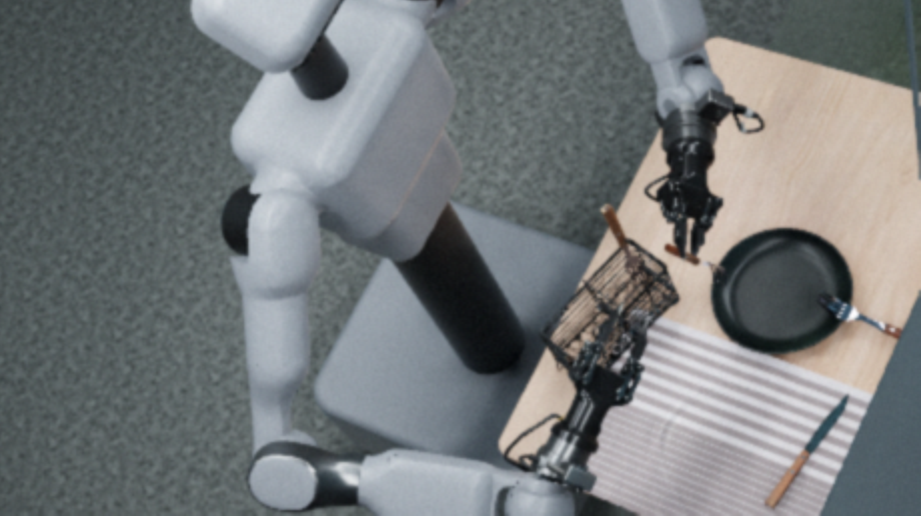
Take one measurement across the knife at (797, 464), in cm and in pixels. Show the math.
Real size ≈ 20.6 cm
Edges: (769, 505), (848, 394)
Size in pixels = √((848 - 769)² + (505 - 394)²) = 136 px
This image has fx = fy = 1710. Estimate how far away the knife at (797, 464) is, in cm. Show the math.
Distance from the camera = focal length · real size / size in pixels = 1710 · 20.6 / 136 = 259.0 cm
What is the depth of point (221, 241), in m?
3.71
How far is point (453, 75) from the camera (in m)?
3.73
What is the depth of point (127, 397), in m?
3.60
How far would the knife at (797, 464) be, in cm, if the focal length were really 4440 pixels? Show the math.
Distance from the camera = focal length · real size / size in pixels = 4440 · 20.6 / 136 = 672.5 cm
